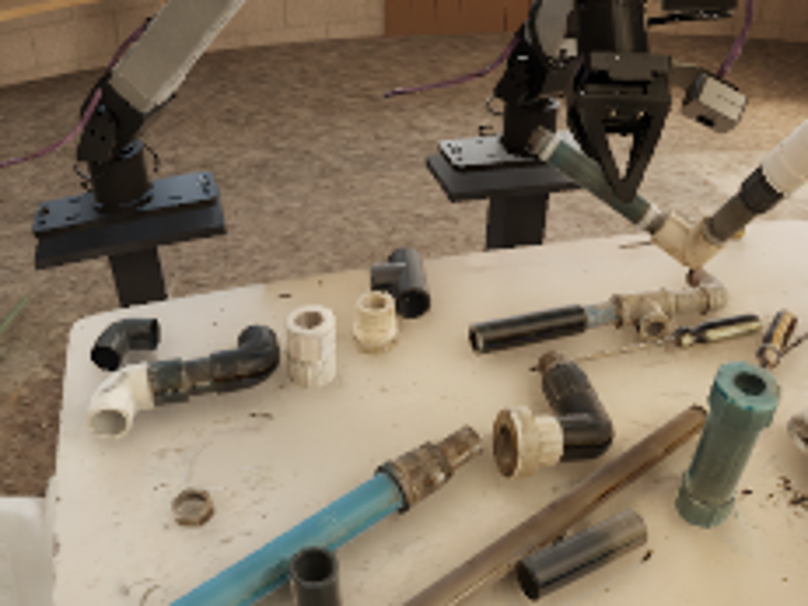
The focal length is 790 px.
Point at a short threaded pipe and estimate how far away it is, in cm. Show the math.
Location: (564, 152)
Endpoints: (532, 134), (660, 226)
Span in the image = √((660 - 532)² + (226 - 134)²) = 158 px
Physical span ≈ 11.5 cm
Depth = focal length × physical span / span in the image = 790 × 11.5 / 158 = 57.5 cm
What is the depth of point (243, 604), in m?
0.45
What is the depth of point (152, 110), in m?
0.68
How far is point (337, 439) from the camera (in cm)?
57.4
